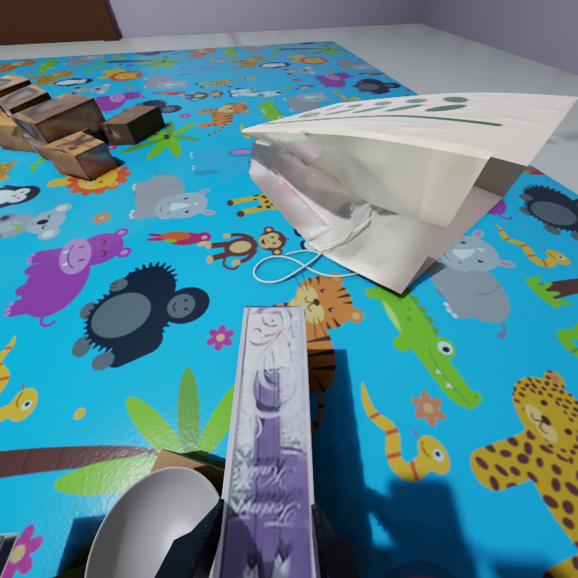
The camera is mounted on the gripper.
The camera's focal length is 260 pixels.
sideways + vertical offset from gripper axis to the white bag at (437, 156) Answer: Right by 0.161 meters, up by 0.264 meters.
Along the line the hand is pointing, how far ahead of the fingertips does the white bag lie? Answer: 0.091 meters.
